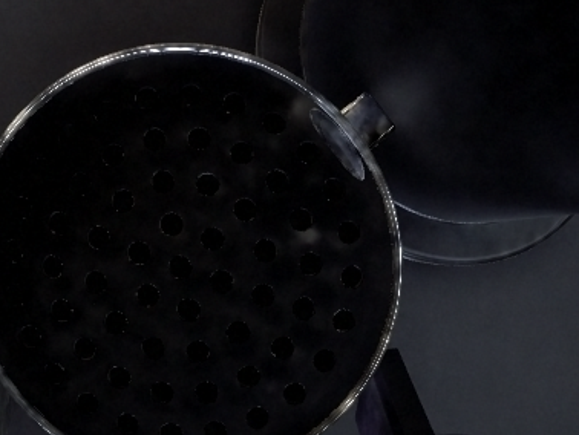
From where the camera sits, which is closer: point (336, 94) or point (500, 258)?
point (336, 94)

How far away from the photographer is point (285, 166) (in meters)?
0.12

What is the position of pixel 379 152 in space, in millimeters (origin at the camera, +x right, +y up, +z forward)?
(22, 15, 137)

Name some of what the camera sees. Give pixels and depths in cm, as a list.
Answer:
- black round drip tray [175, 227]: 11.8 cm

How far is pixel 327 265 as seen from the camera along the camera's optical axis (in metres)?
0.12

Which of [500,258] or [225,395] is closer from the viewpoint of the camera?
[225,395]

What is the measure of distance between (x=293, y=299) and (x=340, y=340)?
13 millimetres

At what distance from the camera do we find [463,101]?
8.9 centimetres

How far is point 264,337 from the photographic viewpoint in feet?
0.37

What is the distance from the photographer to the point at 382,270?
118mm

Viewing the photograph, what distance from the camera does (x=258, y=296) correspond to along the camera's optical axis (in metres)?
0.12

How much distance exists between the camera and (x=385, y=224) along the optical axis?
0.387ft

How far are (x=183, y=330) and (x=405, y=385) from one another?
0.05 m

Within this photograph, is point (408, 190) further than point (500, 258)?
No

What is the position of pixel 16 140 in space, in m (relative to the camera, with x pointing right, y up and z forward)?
(-0.055, 0.015, 0.108)

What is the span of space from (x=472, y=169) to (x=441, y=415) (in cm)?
10.4

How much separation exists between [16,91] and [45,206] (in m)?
0.08

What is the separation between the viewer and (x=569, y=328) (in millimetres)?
188
